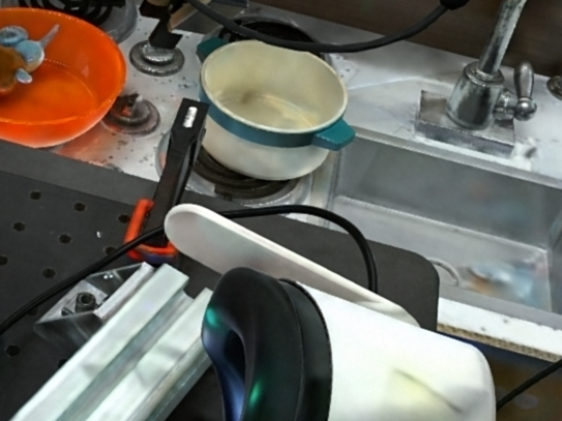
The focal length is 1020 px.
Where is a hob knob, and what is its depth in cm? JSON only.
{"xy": [130, 107], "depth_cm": 88.7}
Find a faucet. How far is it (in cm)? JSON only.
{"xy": [496, 35], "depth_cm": 90.3}
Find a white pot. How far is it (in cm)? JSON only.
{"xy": [254, 103], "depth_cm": 91.7}
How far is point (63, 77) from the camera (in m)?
0.903
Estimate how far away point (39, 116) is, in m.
0.855
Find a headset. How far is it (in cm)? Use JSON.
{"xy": [305, 351], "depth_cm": 31.7}
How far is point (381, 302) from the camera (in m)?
0.363
